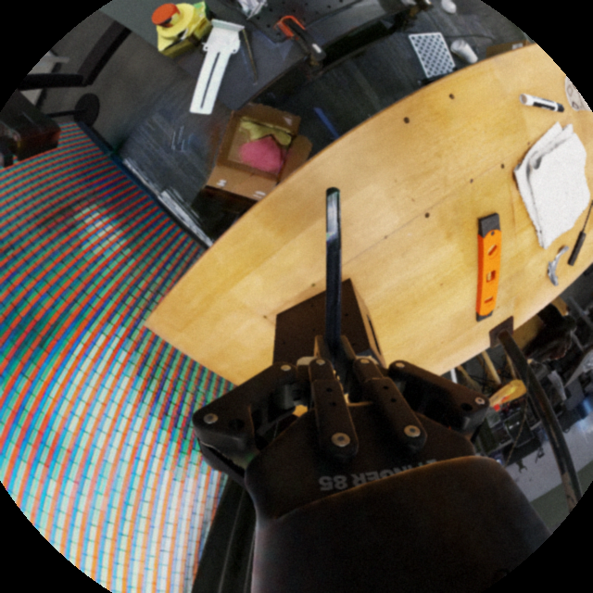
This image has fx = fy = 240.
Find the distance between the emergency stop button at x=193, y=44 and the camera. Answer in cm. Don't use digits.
Twenty centimetres.

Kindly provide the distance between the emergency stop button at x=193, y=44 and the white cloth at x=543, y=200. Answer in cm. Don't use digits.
Sixty-four centimetres.

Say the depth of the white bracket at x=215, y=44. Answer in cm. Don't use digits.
Twenty-two centimetres.

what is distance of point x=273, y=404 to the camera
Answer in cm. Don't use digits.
Twelve centimetres.

